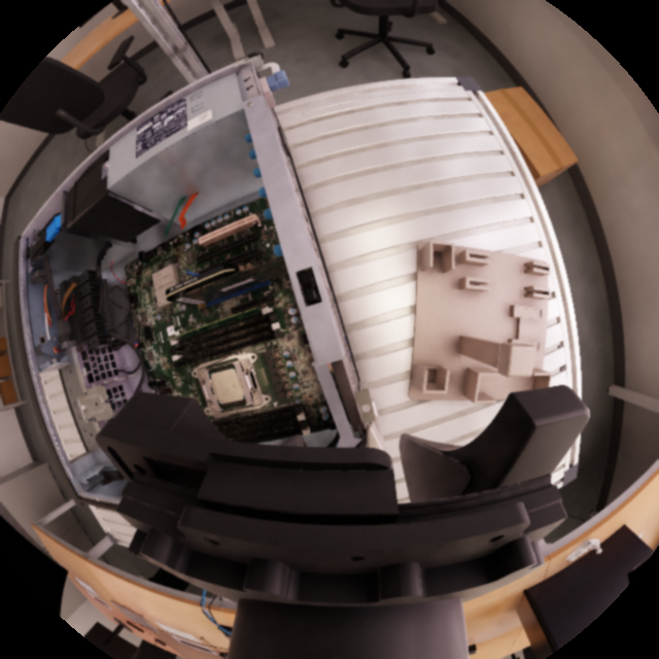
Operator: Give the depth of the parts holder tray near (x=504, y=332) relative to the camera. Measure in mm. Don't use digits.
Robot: Three hundred twenty-two millimetres.
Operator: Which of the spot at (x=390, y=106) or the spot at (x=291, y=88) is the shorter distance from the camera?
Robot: The spot at (x=390, y=106).
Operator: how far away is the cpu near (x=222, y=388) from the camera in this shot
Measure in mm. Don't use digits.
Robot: Three hundred twenty-nine millimetres.
